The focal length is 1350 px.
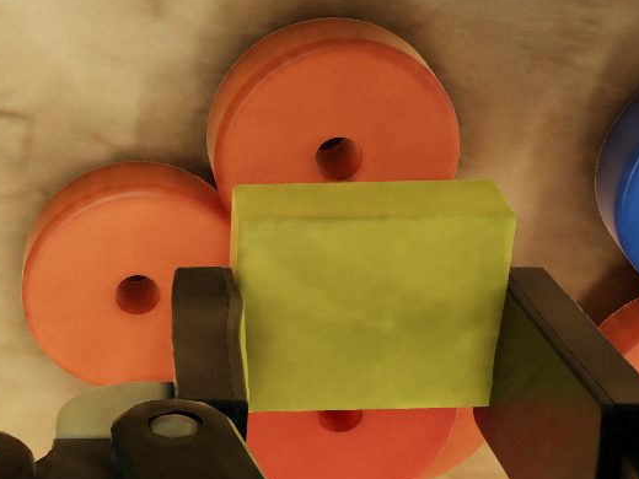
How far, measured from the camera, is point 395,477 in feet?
0.72

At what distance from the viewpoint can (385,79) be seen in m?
0.20

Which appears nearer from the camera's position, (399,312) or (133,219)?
(399,312)

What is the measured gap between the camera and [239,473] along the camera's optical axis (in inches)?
4.57

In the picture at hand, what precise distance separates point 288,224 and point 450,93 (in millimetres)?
66

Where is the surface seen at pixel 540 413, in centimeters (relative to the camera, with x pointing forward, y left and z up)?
(15.4, -2.4, -1.9)

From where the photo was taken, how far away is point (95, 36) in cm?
20.0

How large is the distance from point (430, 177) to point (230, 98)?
33 mm

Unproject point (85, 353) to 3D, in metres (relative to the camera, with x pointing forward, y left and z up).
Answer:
(0.213, 0.037, -0.018)

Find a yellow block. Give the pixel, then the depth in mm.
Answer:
(392,301), 161 mm

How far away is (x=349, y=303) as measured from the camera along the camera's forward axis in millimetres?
160

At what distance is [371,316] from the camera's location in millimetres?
161

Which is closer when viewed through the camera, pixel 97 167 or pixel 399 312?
pixel 399 312

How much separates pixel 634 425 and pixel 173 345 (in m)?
0.05

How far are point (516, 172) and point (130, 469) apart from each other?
0.390ft

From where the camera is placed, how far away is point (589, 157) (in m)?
0.22

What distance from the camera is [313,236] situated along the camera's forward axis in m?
0.16
